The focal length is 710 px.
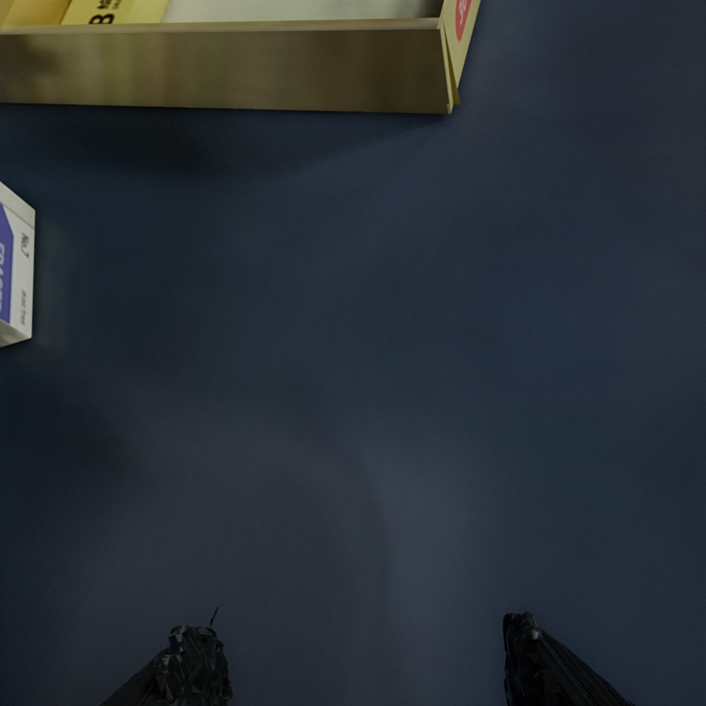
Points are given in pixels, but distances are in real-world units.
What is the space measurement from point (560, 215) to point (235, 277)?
0.078m

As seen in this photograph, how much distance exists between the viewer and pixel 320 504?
0.148m

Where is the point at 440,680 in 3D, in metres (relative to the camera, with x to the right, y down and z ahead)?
(0.016, 0.059, 0.129)

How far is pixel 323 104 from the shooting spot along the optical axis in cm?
18.4

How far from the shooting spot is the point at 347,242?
171 mm

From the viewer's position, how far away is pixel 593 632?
4.93 inches

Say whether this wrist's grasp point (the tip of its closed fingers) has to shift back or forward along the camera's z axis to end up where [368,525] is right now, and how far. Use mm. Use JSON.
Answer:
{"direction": "forward", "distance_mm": 51}

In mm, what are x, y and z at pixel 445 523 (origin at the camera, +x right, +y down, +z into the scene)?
(18, 33, 139)

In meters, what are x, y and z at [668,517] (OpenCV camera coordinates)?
(0.057, 0.030, 0.129)

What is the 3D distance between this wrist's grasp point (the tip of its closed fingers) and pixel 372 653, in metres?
0.044

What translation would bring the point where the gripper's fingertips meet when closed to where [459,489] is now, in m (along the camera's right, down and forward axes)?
(0.020, -0.013, 0.048)

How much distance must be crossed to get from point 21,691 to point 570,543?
0.385 ft

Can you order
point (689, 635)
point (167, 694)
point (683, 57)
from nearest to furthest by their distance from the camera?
point (167, 694) → point (689, 635) → point (683, 57)

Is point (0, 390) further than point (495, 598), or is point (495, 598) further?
point (0, 390)

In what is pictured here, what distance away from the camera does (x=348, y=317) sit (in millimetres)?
163

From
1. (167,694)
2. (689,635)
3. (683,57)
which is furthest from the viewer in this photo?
(683,57)

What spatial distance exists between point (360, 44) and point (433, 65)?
17 millimetres

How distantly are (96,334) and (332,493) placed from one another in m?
0.077

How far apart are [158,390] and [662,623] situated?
11.6cm

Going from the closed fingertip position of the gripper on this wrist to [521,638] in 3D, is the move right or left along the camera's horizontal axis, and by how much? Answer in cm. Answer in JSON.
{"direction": "right", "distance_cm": 1.8}

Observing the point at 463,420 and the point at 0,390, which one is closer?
the point at 463,420

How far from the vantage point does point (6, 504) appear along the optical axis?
16.9 centimetres

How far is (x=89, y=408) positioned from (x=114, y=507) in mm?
26

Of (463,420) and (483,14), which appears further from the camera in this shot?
(483,14)

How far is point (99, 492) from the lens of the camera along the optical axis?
16.3 cm

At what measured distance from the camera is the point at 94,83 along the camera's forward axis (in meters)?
0.202

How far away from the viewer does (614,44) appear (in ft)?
0.561
